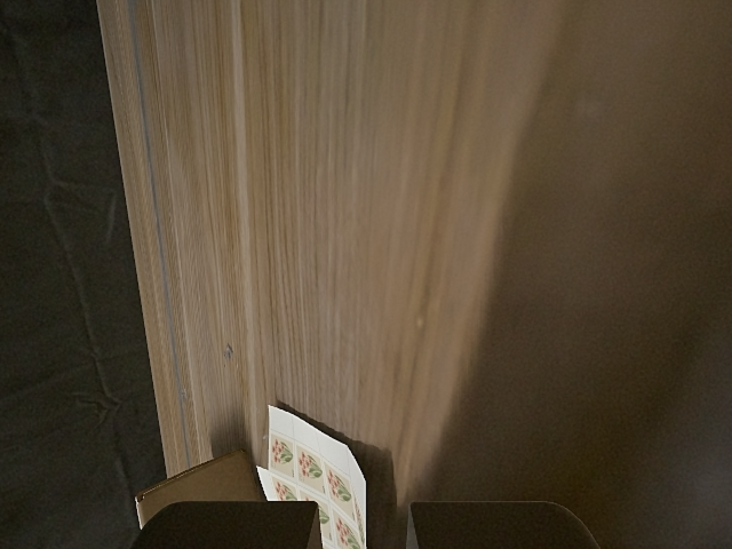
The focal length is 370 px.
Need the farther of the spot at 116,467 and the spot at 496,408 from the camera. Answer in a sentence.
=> Comparing how far the spot at 116,467 and the spot at 496,408 are from the camera, the farther is the spot at 116,467.
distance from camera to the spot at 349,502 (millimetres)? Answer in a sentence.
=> In this image, the depth of the spot at 349,502 is roughly 153 millimeters.
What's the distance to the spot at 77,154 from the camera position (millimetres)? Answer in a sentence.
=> The range from the camera to the spot at 77,154 is 571 millimeters.
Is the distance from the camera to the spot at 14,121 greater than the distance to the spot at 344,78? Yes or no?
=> Yes
